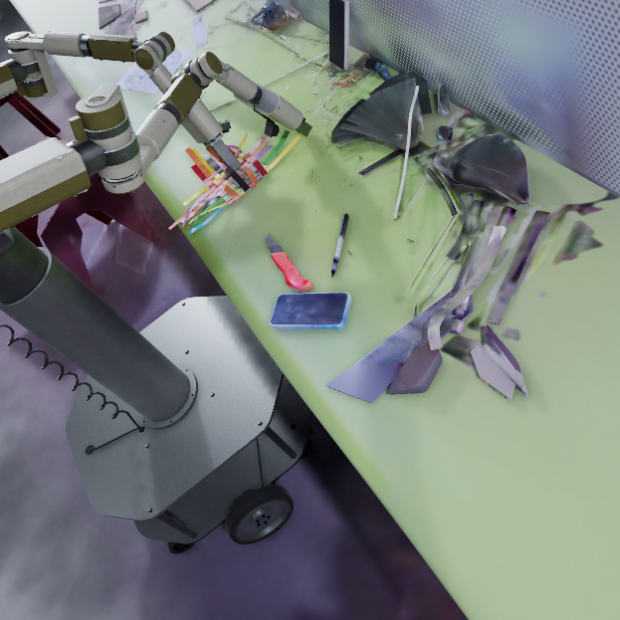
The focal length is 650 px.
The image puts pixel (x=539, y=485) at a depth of 0.90 m.
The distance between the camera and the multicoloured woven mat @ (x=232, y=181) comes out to 1.54 m.
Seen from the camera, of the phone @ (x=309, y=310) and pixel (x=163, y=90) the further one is pixel (x=163, y=90).
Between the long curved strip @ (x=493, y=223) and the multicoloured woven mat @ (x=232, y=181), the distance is 0.65 m.
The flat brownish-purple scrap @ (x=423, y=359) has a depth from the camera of 1.05 m.
